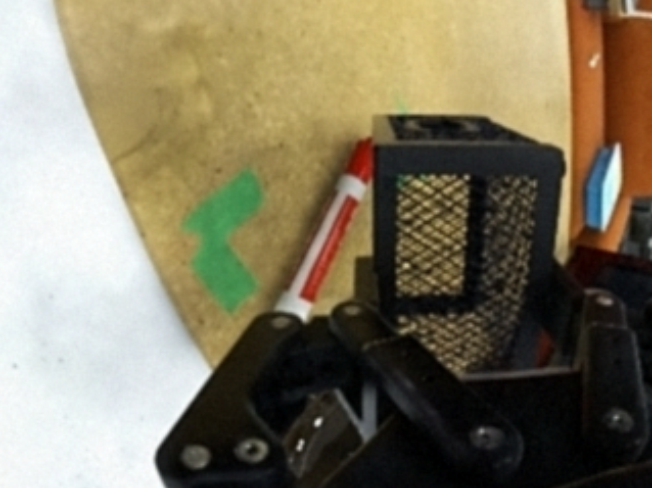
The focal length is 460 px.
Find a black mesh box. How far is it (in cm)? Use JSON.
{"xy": [528, 158], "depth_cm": 13.5}
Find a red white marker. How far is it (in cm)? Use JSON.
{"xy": [348, 194], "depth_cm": 26.1}
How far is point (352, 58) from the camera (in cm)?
26.5
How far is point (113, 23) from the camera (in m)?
0.158
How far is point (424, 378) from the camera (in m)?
0.085
